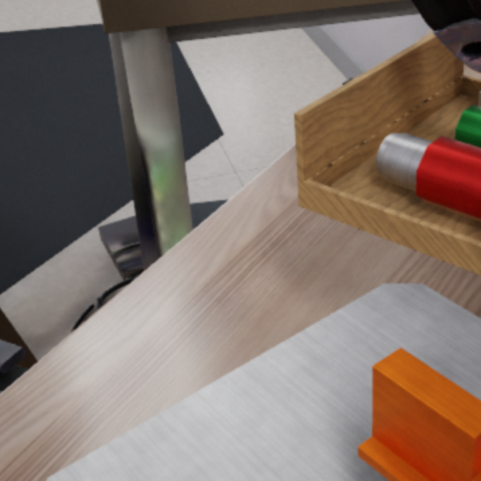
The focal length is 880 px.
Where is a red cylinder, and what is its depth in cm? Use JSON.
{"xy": [470, 194], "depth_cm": 36.5}
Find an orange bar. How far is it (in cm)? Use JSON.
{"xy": [442, 474], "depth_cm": 16.5}
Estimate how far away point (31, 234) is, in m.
1.840
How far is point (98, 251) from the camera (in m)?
1.790
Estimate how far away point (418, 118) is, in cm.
45.4
